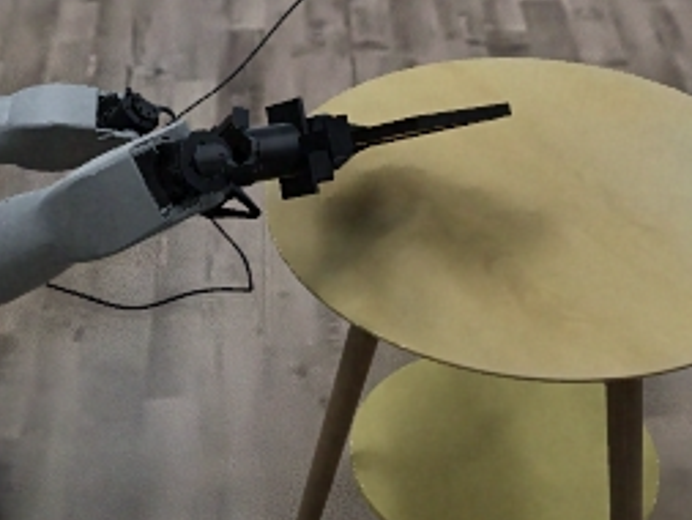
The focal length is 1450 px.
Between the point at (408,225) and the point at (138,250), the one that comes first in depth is the point at (408,225).
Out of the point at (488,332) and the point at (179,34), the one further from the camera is the point at (179,34).
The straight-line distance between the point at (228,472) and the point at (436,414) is 0.45 metres.
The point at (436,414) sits 2.02 metres from the camera.
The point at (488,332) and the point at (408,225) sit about 0.19 metres from each other.
